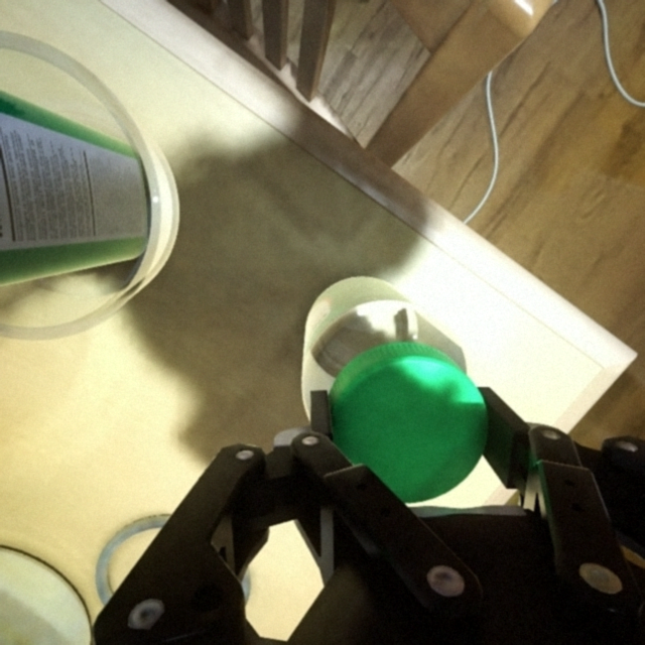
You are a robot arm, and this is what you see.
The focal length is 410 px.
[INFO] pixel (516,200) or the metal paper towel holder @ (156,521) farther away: pixel (516,200)
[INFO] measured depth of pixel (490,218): 105.6 centimetres
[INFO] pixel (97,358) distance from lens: 31.0 centimetres
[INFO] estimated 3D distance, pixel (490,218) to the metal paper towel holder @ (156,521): 101.7 centimetres
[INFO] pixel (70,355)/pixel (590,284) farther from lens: pixel (590,284)
